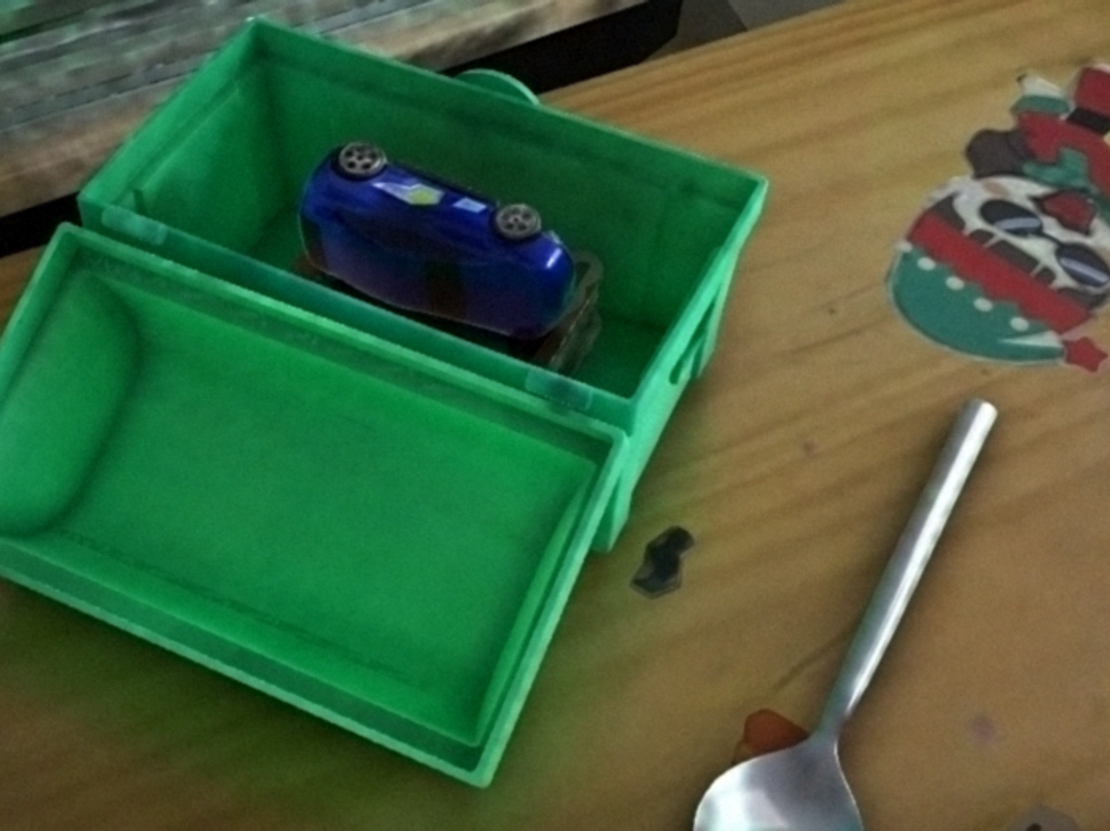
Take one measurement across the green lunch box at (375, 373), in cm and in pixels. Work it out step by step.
Actual size ≈ 14.4 cm
Edges: (55, 232), (632, 487)
Size in pixels = sqrt((632 - 55)^2 + (487 - 232)^2) = 631 px
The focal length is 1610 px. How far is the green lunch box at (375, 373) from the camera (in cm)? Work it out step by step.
Distance = focal length * actual size / size in pixels = 1610 * 14.4 / 631 = 36.7 cm
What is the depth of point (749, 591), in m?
0.382
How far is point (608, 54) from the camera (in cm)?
100.8
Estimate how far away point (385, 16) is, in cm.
90.1
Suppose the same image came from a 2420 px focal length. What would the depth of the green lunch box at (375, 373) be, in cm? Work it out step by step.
Distance = focal length * actual size / size in pixels = 2420 * 14.4 / 631 = 55.2 cm
